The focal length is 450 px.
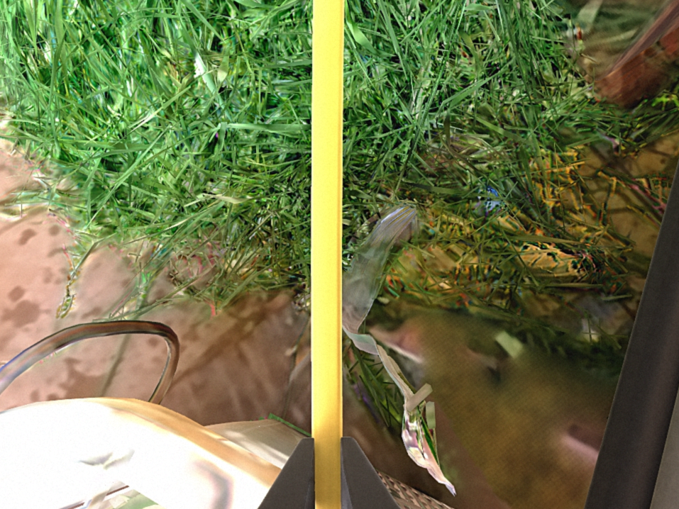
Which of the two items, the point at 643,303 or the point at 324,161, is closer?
the point at 324,161

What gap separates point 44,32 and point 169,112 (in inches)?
7.79

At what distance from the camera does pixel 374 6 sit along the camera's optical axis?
51.0 cm

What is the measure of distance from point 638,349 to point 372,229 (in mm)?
289

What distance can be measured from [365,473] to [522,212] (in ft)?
1.65

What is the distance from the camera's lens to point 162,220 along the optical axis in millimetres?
548

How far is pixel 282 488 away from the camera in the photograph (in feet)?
0.25

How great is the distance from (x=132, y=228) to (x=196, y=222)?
0.315 feet

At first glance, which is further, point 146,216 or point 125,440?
point 146,216

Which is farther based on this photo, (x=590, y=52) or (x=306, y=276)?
(x=590, y=52)

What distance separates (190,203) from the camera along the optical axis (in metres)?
0.49

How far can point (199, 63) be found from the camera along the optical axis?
0.46 m

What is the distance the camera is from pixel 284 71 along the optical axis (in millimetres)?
495

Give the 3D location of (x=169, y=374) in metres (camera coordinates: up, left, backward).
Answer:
(-0.065, 0.092, -0.239)

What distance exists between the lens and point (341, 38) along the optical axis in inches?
4.27

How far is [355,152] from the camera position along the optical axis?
0.56 meters

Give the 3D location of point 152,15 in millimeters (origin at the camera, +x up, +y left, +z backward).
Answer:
(243, 189, -450)
